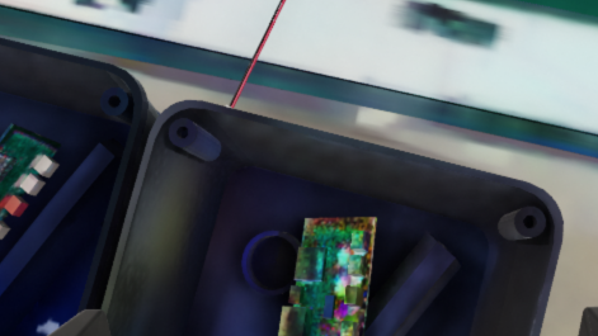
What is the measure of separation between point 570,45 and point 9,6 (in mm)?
261

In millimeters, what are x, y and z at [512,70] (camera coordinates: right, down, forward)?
(94, -43, 326)

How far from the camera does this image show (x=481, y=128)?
0.329m

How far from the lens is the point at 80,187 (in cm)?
31.9

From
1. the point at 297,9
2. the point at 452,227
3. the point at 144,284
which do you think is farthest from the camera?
the point at 297,9

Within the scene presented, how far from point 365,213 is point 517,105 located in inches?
3.23

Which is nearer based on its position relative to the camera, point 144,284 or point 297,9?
point 144,284

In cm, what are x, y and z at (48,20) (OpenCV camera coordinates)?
(-11.9, -7.0, 36.6)

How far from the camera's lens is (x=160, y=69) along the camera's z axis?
35.4cm

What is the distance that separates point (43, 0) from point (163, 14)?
0.193 feet

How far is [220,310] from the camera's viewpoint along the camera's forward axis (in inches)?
13.02

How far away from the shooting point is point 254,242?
0.319 metres

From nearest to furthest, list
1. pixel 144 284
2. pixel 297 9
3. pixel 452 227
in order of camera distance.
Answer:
pixel 144 284
pixel 452 227
pixel 297 9

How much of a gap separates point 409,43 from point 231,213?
0.110 metres

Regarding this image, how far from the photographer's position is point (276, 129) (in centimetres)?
25.8

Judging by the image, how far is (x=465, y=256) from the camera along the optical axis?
0.316 m

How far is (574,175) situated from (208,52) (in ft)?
0.572

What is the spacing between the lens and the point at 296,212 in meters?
0.330

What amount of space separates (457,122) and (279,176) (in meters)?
0.083

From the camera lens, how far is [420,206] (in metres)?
0.313

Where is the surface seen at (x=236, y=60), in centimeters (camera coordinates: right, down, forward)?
(-2.9, -5.0, 35.0)
